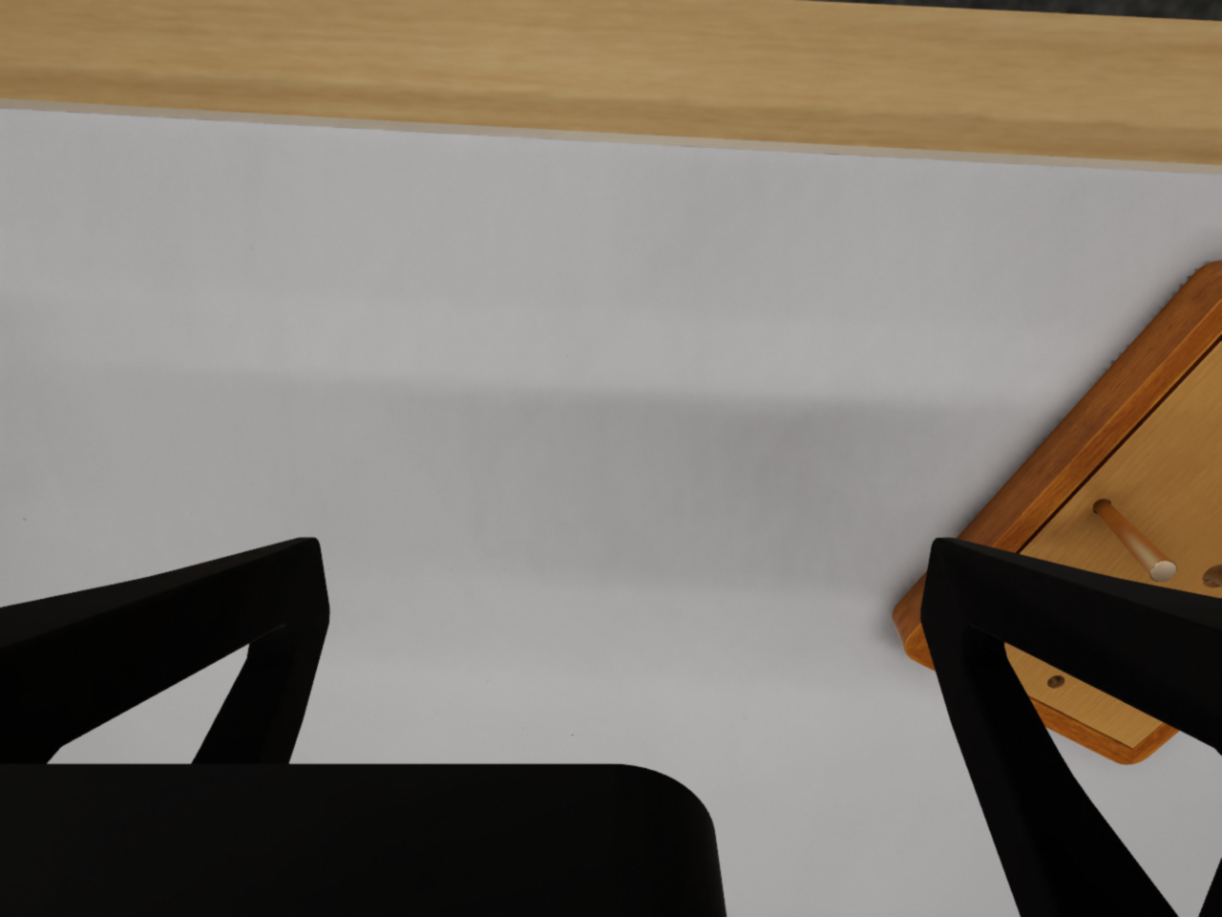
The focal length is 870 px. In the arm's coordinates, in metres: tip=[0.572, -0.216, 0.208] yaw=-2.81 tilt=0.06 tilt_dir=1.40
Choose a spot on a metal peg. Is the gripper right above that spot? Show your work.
Metal peg: at (1154, 569)
Spot straight below the gripper: (634, 265)
Gap right in the image ≈ 0.159 m
Gap up in the image ≈ -0.076 m
Image right, in the arm's axes = (cos(yaw), sin(yaw)) = (cos(-2.81), sin(-2.81)) = (-0.946, -0.326)
Image up, in the arm's axes = (-sin(yaw), cos(yaw)) = (0.326, -0.946)
Move = gap right · image right + gap up · image up = 0.159 · (-0.946, -0.326) + (-0.076) · (0.326, -0.946) = (-0.175, 0.020) m
New position = tip + move = (0.572, -0.216) + (-0.175, 0.020) = (0.397, -0.196) m
Length of the move = √((-0.175)² + 0.020²) = 0.176 m
Lined up (within 0.02 m)? 0.176 ≥ 0.02, so no
